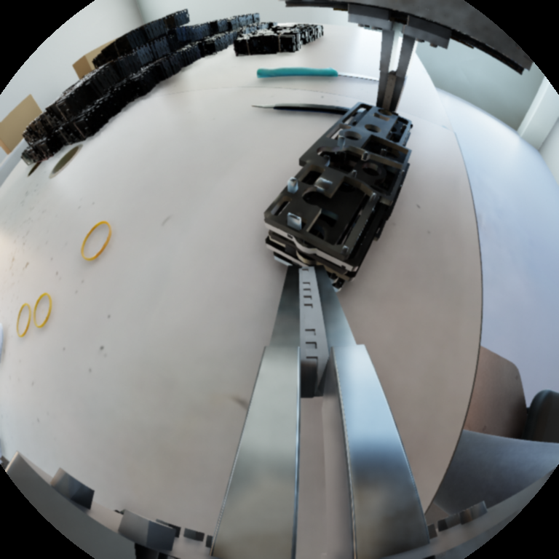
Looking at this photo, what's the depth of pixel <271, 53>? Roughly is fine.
0.29m
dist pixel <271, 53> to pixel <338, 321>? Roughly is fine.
0.51m
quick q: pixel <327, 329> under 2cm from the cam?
no
